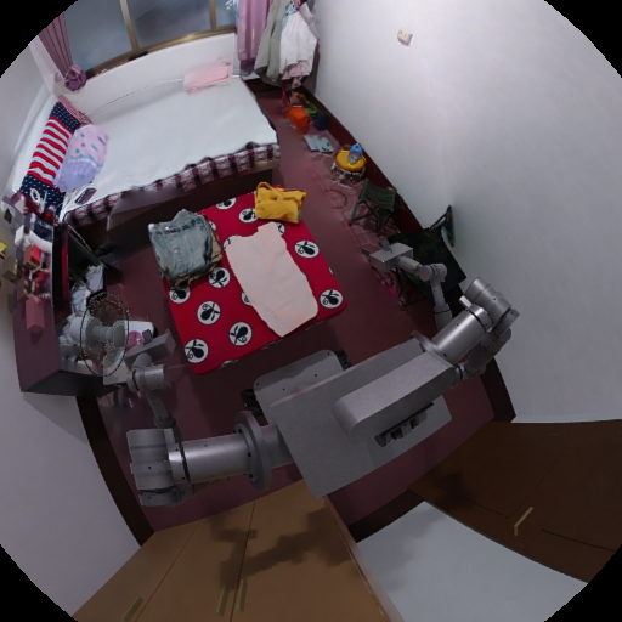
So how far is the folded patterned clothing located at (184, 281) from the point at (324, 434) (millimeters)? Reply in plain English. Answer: It comes to 1061 mm.
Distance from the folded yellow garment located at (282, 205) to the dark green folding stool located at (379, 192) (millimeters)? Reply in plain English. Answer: About 923 mm apart.
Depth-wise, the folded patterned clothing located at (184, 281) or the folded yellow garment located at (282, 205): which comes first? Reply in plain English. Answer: The folded patterned clothing sits closer.
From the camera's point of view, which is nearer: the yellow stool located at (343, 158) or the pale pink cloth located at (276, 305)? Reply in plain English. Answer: the pale pink cloth
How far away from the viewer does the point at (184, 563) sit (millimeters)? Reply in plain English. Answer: About 724 mm.
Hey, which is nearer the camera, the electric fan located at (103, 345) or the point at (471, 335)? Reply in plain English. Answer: Should be the point at (471, 335).
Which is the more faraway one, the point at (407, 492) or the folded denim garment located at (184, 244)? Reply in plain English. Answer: The point at (407, 492), it's more distant.
